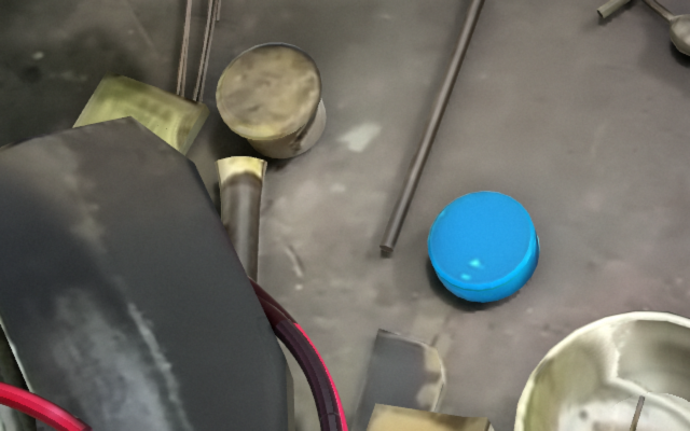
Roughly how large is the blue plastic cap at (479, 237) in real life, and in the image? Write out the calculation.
True size ≈ 3.3 cm
Edge pixels: (462, 195), (504, 298)
Size in pixels = √((504 - 462)² + (298 - 195)²) = 111 px
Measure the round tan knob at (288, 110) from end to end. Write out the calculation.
True size ≈ 3.6 cm
Edge pixels: (235, 57), (317, 139)
Size in pixels = √((317 - 235)² + (139 - 57)²) = 116 px
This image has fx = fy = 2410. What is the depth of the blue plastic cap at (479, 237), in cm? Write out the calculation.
Depth = focal length · true size / size in pixels = 2410 · 3.3 / 111 = 71.6 cm
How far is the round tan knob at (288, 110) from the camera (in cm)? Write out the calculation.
Depth = focal length · true size / size in pixels = 2410 · 3.6 / 116 = 74.8 cm
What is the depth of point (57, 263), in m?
0.69
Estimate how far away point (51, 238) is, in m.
0.70
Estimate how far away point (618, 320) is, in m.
0.66
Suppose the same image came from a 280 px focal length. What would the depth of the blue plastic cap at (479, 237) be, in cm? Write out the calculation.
Depth = focal length · true size / size in pixels = 280 · 3.3 / 111 = 8.3 cm
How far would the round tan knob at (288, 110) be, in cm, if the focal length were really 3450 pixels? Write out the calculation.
Depth = focal length · true size / size in pixels = 3450 · 3.6 / 116 = 107.1 cm
